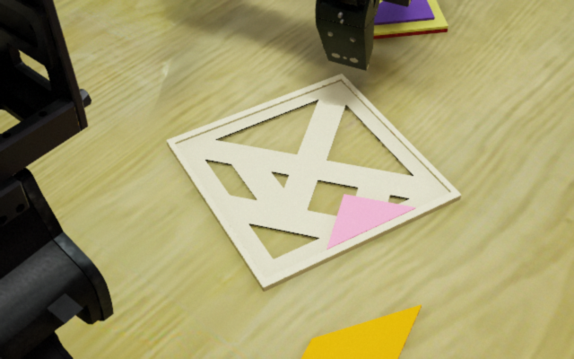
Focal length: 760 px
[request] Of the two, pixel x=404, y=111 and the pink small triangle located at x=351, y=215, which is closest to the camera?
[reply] The pink small triangle located at x=351, y=215.
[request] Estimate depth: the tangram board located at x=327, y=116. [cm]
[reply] Approximately 49.4 cm.
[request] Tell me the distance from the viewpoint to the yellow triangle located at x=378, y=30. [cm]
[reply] Approximately 55.3 cm.
